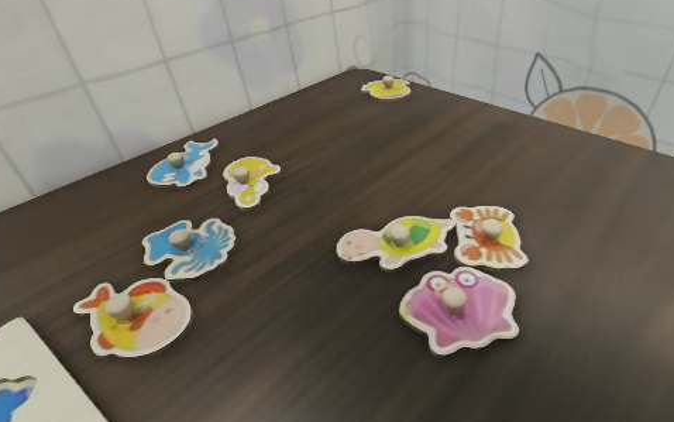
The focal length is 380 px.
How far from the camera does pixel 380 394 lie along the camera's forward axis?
0.565ft

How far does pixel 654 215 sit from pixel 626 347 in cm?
12.1

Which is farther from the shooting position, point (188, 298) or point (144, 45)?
point (144, 45)

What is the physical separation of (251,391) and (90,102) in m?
0.283

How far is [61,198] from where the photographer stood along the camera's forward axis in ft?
1.054

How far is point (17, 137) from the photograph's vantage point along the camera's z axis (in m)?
0.309

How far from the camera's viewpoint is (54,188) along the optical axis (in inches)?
13.25

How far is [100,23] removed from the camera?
0.319m

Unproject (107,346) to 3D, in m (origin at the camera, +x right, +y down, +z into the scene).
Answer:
(-0.117, 0.070, 0.204)

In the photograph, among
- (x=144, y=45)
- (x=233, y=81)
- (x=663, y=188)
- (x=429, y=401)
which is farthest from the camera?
(x=233, y=81)

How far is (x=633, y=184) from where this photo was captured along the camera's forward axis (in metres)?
0.271

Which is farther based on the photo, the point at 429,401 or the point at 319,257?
the point at 319,257

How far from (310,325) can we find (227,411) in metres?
0.055

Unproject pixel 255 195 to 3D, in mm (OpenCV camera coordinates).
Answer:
(-60, -12, 295)

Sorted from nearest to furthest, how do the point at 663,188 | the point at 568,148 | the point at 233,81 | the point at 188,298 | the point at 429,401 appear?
the point at 429,401 → the point at 188,298 → the point at 663,188 → the point at 568,148 → the point at 233,81

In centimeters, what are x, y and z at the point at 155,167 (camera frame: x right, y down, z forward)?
(-15.4, -3.7, 34.0)

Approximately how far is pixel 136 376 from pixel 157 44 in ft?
0.927

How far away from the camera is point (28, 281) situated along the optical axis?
252mm

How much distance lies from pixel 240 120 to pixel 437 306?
0.973 feet

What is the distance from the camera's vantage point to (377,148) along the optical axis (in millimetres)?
341

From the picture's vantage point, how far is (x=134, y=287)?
23.4 centimetres

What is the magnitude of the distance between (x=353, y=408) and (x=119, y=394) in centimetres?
11.1

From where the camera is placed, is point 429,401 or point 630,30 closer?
point 429,401
